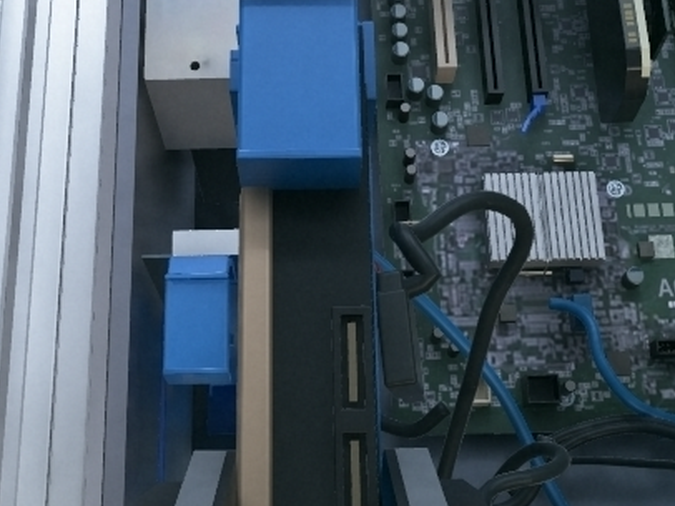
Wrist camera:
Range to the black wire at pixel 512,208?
0.255m
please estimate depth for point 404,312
0.224m
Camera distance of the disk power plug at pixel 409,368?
0.219m
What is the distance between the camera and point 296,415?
0.140m
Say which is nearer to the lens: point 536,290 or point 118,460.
Point 118,460
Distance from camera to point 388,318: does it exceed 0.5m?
No
